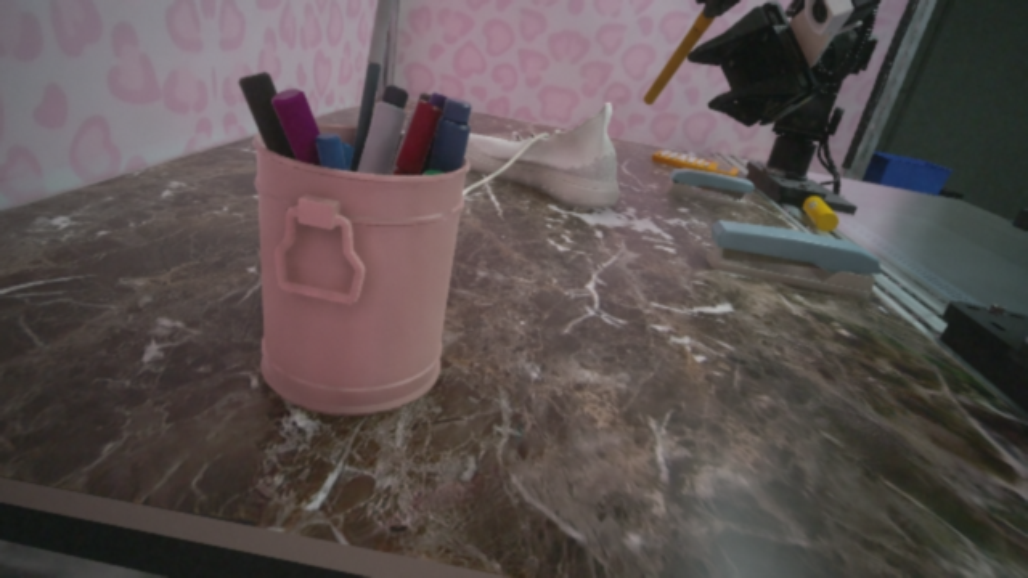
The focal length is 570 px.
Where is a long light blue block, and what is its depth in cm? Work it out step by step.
Position in the image: (831, 265)
Endpoints: (714, 242), (879, 274)
Size in the image = √((879 − 714)² + (274 − 242)²) = 168 px
Physical size ≈ 15.2 cm
Distance from the camera = focal length × physical size ÷ size in the image = 570 × 15.2 ÷ 168 = 51.6 cm
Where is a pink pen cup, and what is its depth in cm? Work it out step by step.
Position in the image: (371, 276)
Endpoints: (261, 270), (447, 291)
Size in the image = √((447 − 261)² + (291 − 270)²) = 187 px
Physical size ≈ 8.2 cm
Distance from the camera = focal length × physical size ÷ size in the image = 570 × 8.2 ÷ 187 = 25.0 cm
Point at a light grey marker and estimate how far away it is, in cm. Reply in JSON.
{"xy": [375, 154], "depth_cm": 27.8}
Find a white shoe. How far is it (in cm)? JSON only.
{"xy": [574, 169], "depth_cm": 63.3}
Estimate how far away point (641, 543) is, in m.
0.220
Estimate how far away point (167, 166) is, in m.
0.538
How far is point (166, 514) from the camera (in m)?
0.201
